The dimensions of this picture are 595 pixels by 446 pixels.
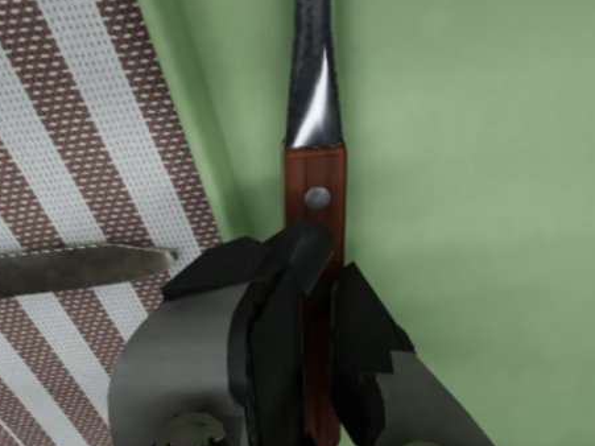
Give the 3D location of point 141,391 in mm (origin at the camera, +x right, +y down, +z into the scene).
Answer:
(-22, 24, 82)

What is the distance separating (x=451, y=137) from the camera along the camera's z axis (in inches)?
4.85

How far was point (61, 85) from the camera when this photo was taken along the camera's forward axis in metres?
0.123

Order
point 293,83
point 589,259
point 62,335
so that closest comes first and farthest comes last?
point 293,83
point 589,259
point 62,335

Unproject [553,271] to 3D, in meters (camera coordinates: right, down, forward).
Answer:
(0.066, 0.012, 0.146)

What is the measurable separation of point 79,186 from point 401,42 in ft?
0.270

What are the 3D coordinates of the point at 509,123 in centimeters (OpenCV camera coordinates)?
(4.6, -2.1, 12.1)

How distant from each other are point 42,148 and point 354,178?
0.235ft

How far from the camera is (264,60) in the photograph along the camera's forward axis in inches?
4.48

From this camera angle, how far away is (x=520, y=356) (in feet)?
0.547

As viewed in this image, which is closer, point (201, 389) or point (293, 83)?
point (201, 389)

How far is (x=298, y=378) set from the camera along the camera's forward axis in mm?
113

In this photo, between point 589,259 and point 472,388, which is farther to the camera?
point 472,388

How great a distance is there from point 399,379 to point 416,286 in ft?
0.177

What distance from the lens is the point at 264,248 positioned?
9.3 cm

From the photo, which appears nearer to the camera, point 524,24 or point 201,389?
point 201,389

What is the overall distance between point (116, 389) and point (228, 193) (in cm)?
5.4

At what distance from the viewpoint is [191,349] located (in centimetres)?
8.2

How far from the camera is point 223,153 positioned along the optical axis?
123 mm

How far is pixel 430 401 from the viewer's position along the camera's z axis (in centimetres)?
9.6

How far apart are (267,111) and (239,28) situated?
0.059 feet

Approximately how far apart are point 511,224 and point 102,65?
100 millimetres

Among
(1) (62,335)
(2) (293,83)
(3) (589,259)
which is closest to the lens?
(2) (293,83)
